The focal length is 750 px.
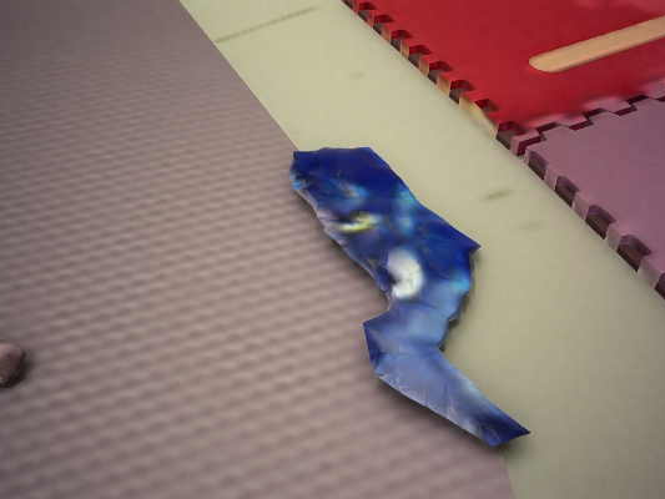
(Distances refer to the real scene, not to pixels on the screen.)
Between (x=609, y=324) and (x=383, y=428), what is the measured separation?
119mm

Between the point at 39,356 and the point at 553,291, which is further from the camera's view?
the point at 553,291

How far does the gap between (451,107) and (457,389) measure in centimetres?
24.7

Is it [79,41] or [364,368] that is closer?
[364,368]

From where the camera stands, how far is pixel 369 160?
0.400m

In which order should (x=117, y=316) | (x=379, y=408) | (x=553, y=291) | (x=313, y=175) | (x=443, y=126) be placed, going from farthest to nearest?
(x=443, y=126) → (x=313, y=175) → (x=553, y=291) → (x=117, y=316) → (x=379, y=408)

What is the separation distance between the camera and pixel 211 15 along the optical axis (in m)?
0.576

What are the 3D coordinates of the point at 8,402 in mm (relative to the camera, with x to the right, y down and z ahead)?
(-120, 56, 281)

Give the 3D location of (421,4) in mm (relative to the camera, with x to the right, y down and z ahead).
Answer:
(68, -189, 579)

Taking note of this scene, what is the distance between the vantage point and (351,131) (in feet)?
1.471

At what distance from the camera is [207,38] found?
0.533 m

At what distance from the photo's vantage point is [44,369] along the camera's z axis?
0.294m

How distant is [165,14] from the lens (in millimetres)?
563

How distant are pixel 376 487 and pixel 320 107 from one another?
273 mm

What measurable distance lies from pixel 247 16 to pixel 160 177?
229 mm

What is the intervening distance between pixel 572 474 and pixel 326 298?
0.122m

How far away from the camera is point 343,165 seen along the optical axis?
1.278 feet

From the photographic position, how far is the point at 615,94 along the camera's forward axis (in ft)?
1.551

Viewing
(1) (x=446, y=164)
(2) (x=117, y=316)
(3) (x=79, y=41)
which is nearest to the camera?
(2) (x=117, y=316)

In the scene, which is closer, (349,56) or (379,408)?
(379,408)

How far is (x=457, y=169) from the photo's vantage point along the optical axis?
420 millimetres

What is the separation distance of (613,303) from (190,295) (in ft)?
0.618

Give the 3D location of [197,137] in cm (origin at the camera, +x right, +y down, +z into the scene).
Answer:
(-7.6, -6.3, 42.9)
